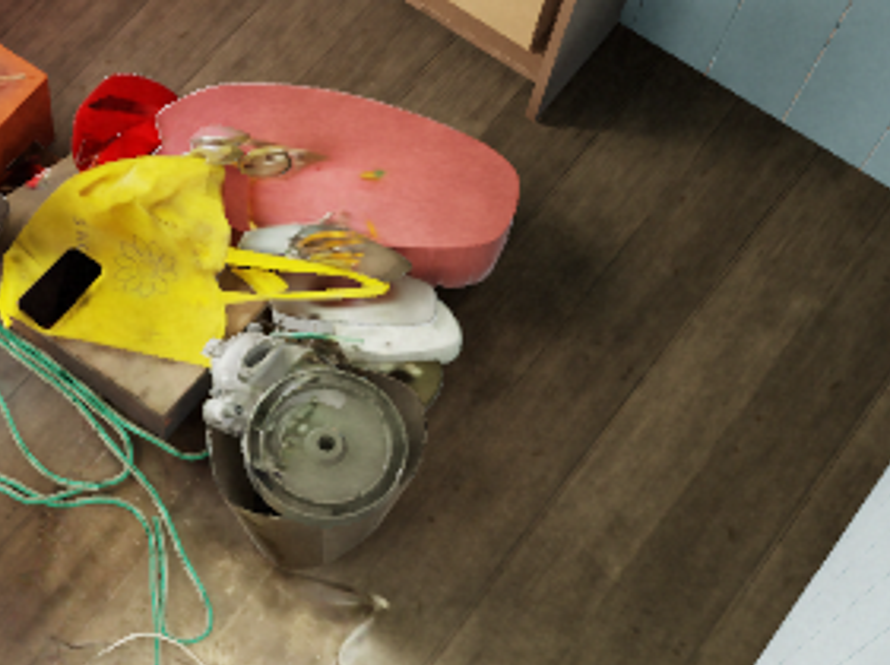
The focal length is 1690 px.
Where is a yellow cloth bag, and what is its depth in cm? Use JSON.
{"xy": [121, 216], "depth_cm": 319.8}
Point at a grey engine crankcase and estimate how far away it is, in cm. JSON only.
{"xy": [343, 441], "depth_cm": 305.7}
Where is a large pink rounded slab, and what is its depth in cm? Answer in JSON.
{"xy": [416, 185], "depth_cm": 322.4}
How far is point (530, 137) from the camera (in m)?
3.539
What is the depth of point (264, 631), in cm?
311.8
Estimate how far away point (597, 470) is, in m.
3.253
